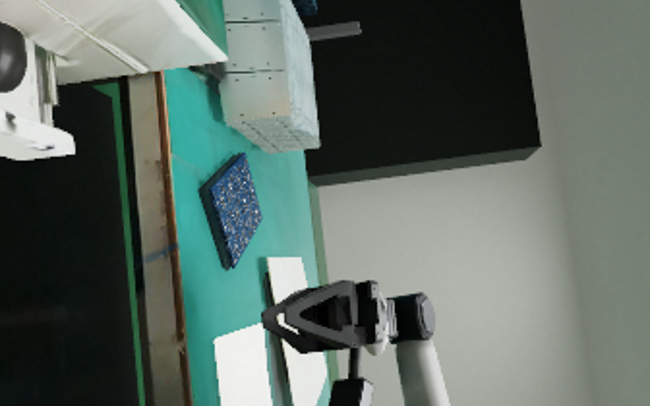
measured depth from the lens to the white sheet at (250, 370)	848 mm
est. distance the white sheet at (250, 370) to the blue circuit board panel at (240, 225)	250 mm
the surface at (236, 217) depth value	843 mm
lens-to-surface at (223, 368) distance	742 mm
